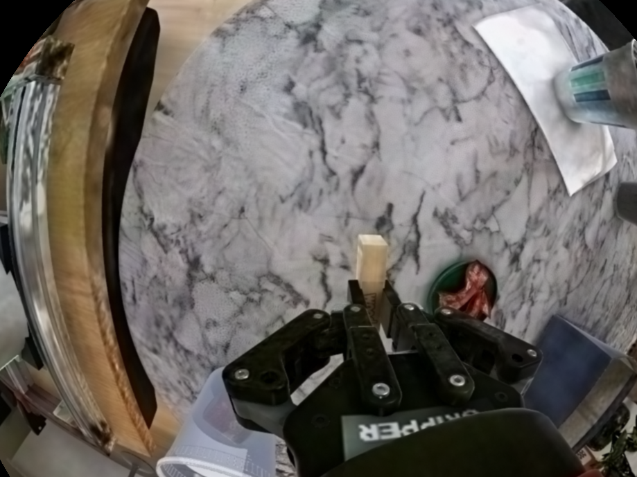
Before approaching the dark plastic cup at [624, 209], the arm must first move 41 cm to the right and 9 cm up.
For alignment with the red sachet at [472, 285], the direction of travel is right.
Only counting the approach direction, the white paper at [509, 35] is forward of the fingertip plane by 7 cm.
The gap between the jaw tips and the striped cup at [572, 96] is about 31 cm.
